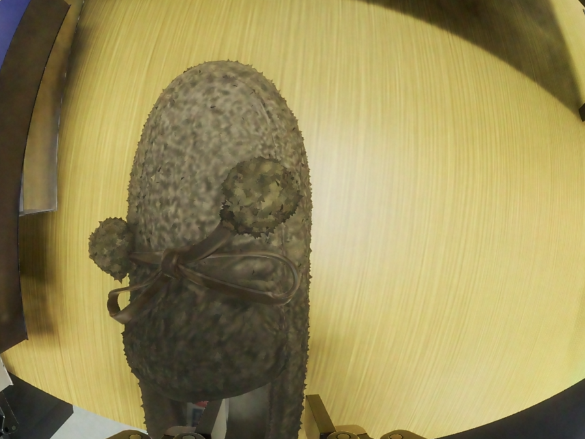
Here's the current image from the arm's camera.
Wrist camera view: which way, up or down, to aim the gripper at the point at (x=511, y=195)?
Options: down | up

up

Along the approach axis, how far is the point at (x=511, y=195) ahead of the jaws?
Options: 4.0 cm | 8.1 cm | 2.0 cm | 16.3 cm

2.0 cm

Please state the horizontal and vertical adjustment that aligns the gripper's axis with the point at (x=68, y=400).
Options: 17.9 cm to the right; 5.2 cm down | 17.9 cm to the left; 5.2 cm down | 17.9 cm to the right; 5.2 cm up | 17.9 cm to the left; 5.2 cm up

17.9 cm to the left; 5.2 cm down

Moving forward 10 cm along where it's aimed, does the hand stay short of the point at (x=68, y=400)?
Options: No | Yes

No

